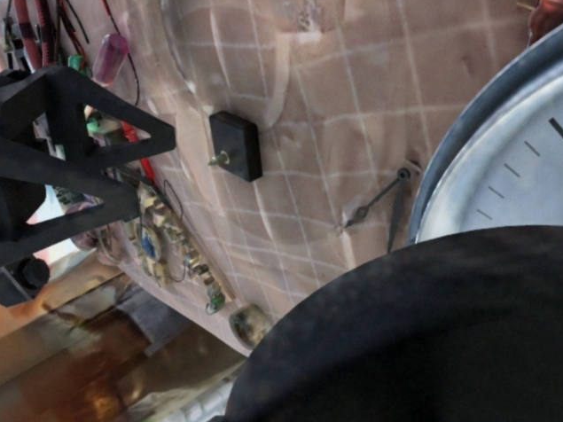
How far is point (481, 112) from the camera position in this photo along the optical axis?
0.188 meters

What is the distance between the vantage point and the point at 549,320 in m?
0.095

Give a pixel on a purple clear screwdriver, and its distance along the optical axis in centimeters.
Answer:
(116,55), 49.6 centimeters

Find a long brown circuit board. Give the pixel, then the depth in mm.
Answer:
[160,208], 583 mm

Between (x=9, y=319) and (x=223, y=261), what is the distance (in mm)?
741

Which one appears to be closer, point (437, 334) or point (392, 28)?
point (437, 334)

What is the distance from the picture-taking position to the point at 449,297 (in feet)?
0.315

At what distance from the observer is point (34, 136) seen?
0.353 metres

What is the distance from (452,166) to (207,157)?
0.320 metres

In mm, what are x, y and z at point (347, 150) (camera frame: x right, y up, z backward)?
(42, 38, -338)

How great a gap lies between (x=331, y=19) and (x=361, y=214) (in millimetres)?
123

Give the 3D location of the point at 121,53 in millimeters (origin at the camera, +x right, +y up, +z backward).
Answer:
(-145, 143, -497)

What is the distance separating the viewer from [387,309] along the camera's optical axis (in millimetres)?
99

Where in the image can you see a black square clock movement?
[226, 128]

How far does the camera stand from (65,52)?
637 mm

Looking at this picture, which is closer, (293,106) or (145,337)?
(293,106)

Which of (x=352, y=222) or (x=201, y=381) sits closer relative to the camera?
(x=352, y=222)

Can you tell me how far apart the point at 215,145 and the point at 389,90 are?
181mm

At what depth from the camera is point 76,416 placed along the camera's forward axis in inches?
32.98

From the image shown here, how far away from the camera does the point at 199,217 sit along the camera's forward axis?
548 millimetres
